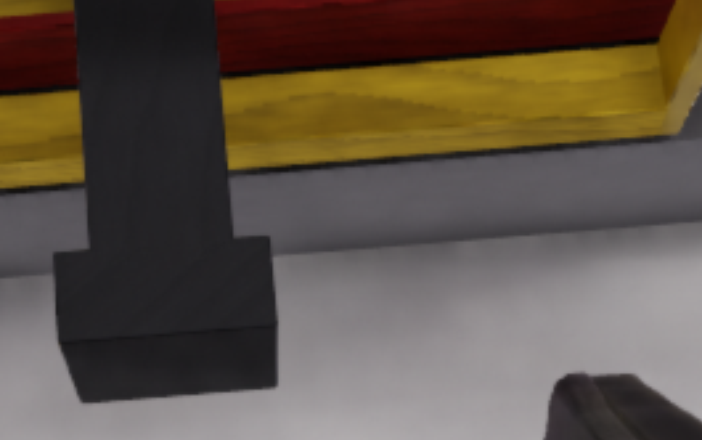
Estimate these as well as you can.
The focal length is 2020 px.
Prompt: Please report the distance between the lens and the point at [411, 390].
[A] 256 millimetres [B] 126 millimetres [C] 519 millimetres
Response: A

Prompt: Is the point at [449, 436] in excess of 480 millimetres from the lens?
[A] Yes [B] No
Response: B

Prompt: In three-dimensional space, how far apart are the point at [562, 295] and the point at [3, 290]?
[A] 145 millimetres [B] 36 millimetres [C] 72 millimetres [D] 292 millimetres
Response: C

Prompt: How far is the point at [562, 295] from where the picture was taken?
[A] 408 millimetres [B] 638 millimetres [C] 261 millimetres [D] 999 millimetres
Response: C

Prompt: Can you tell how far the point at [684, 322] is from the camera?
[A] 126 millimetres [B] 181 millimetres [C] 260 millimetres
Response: C

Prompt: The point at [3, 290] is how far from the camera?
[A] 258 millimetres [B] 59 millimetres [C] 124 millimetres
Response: A

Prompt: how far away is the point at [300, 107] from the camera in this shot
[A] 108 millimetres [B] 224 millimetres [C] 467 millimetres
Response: B

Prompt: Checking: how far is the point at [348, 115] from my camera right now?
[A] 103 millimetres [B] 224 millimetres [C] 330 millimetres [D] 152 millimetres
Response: B

